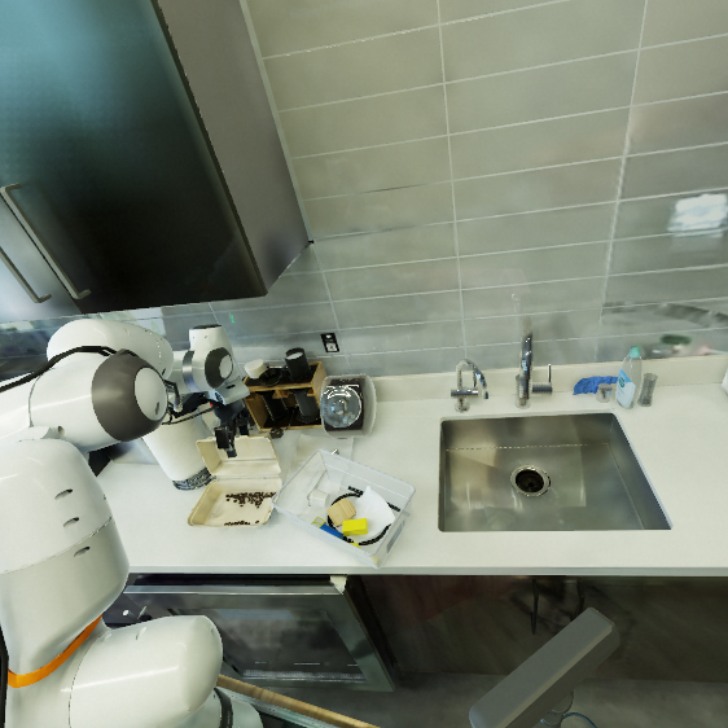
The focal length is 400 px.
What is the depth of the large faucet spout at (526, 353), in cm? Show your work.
Physical span ~ 21.8 cm
Edges: (526, 316), (526, 399)
Span in the image = 399 - 316 = 83 px
Depth = focal length * physical span / span in the image = 400 * 21.8 / 83 = 105.1 cm
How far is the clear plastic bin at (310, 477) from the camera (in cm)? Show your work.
Physical span ~ 33.1 cm
Edges: (294, 473), (402, 531)
Span in the image = sqrt((402 - 294)**2 + (531 - 473)**2) = 123 px
Depth = focal length * physical span / span in the image = 400 * 33.1 / 123 = 107.6 cm
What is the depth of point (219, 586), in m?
1.012
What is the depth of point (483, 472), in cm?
132.2
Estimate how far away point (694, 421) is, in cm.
116.1
